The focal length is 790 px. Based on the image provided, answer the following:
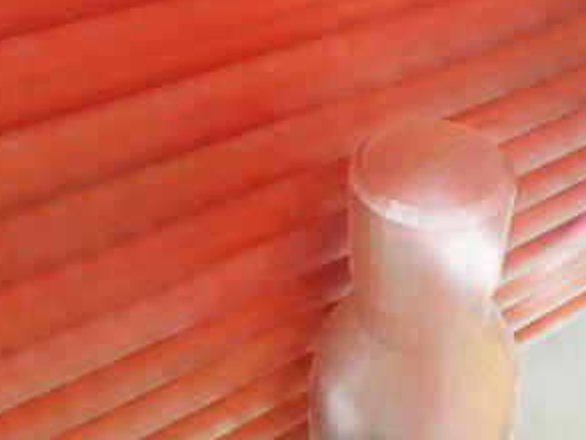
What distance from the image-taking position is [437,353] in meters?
0.101

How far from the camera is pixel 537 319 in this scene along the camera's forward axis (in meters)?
0.185

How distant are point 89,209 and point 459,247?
44 mm

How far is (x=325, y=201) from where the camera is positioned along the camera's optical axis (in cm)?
11.9

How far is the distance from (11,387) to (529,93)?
8.9cm

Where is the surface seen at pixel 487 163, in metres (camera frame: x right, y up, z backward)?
(0.023, 0.007, -0.091)

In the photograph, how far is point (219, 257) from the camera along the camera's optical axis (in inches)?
4.56

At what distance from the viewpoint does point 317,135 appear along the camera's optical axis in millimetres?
109

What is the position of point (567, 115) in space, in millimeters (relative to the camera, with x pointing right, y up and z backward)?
(50, 19, -140)

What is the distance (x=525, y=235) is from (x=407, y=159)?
74 millimetres

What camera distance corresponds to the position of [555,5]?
0.389ft

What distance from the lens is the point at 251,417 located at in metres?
0.145

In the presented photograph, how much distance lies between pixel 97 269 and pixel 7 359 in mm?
16

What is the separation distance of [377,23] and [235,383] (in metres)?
0.066

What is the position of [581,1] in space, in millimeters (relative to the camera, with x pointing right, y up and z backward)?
(46, 35, -121)

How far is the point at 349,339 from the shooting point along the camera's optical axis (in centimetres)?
10.8

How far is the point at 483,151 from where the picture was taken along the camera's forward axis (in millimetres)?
93

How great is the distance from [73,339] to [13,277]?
0.045 ft
